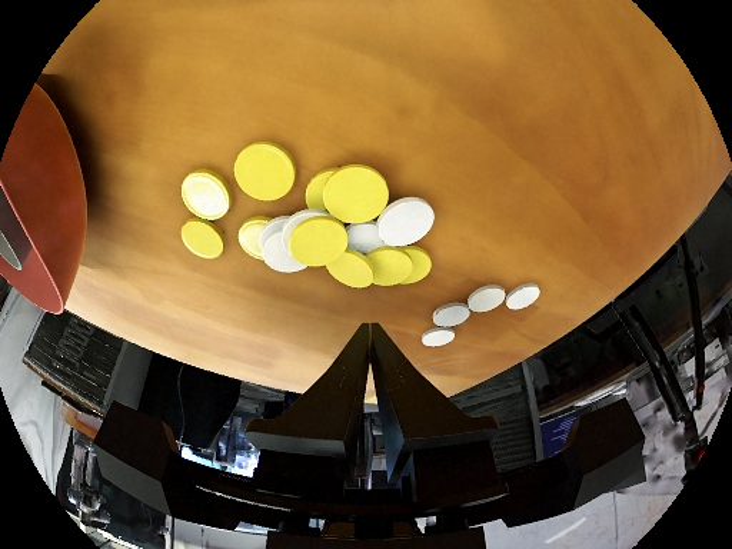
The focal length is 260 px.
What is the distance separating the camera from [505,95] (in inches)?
3.09

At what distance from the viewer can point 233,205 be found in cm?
11.8

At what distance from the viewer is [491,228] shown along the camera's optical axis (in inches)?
5.15

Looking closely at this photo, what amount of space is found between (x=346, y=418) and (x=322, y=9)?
0.13 meters

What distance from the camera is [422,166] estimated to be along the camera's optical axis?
0.348ft

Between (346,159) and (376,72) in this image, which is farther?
(346,159)

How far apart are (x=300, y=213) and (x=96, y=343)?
1.65 metres

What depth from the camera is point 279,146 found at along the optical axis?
0.10 metres

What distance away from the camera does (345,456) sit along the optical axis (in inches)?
2.52

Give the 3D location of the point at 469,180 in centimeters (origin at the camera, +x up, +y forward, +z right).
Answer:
(4.3, 11.0, 4.8)

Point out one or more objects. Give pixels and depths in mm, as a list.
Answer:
- yellow disc [355, 188]: 106 mm
- white disc [280, 256]: 129 mm

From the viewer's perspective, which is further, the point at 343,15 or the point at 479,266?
the point at 479,266

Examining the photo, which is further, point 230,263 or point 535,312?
point 535,312

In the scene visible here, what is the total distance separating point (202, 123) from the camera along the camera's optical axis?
85 millimetres

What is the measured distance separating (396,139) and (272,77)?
0.183 ft

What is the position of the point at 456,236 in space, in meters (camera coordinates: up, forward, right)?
(0.021, 0.136, 0.049)

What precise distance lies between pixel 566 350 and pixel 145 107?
197.7 centimetres

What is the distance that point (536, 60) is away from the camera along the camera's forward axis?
0.06 metres
